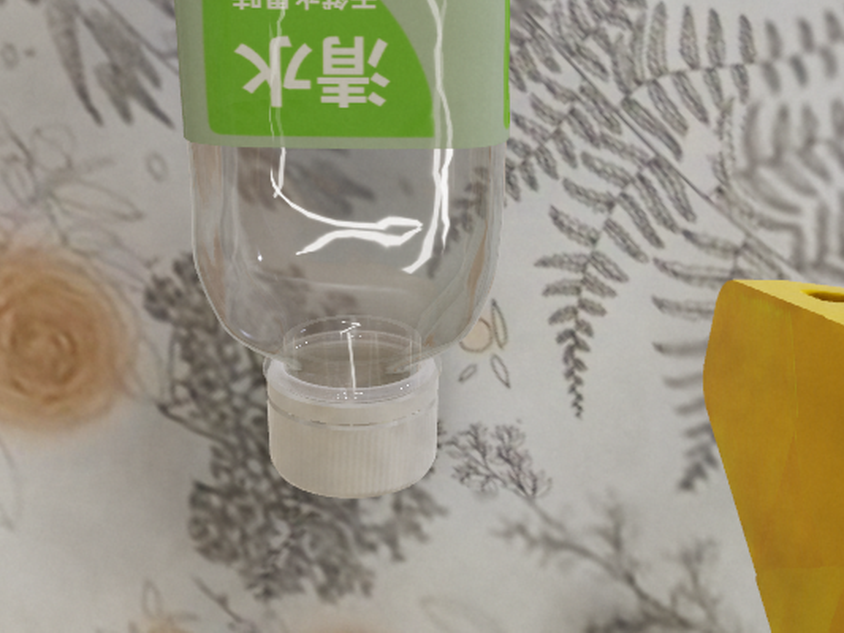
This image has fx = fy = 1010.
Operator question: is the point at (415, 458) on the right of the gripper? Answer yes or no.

Yes

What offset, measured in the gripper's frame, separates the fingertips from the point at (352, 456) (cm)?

Right: 0.0 centimeters, then down: 5.3 centimeters, then forward: 4.2 centimeters

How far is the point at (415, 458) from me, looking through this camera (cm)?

About 17.4 centimeters

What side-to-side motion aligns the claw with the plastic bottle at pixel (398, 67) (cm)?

Right: 0.7 centimeters

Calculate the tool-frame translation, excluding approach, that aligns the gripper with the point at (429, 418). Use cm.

Right: 1.4 centimeters, then down: 5.2 centimeters

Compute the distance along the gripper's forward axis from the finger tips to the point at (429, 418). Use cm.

About 5.1 centimeters

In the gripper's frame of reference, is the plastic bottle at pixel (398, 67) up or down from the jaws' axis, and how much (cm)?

Up: 1.3 centimeters

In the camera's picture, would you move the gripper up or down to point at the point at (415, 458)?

Down

